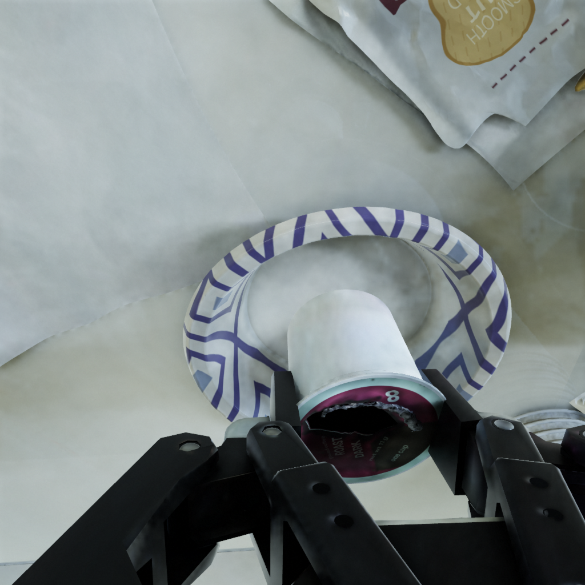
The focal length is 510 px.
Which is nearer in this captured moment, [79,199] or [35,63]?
[35,63]

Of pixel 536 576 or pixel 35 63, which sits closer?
pixel 536 576

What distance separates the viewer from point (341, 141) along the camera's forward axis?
0.696 ft

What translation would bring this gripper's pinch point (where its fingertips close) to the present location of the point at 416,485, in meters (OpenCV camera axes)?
(0.074, 0.111, 0.216)

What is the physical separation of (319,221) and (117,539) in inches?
5.29

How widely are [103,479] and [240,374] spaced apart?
17.0cm

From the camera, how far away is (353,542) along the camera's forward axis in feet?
0.249

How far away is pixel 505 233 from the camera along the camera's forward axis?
0.245 meters

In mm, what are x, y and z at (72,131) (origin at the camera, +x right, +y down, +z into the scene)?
(-88, -65, 203)

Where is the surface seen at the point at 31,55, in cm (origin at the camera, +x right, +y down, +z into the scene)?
(-9.5, -8.7, 18.5)

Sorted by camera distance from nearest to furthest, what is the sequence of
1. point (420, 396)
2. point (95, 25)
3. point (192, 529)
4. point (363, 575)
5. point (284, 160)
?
point (363, 575), point (192, 529), point (420, 396), point (95, 25), point (284, 160)

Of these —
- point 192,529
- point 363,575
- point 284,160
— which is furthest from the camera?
point 284,160

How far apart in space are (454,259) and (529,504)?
133 mm

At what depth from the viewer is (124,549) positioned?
80 mm

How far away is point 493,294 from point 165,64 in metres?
0.162

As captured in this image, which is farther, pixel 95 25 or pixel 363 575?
pixel 95 25

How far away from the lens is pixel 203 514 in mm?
109

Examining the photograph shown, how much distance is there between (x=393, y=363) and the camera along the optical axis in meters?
0.143

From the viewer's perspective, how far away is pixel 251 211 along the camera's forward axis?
23.0cm

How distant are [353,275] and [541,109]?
4.24 inches

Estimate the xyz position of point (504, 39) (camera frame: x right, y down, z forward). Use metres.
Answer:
(0.074, -0.089, 0.178)

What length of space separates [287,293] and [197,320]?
0.186ft

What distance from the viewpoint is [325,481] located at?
9.0 centimetres

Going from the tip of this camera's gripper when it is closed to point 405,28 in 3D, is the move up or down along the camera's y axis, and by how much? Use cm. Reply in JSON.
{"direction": "up", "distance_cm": 12.7}

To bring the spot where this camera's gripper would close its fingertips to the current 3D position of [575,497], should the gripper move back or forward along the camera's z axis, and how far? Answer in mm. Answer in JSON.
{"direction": "back", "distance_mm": 53}

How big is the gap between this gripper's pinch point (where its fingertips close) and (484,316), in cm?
9.6

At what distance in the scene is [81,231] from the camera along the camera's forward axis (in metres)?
0.232
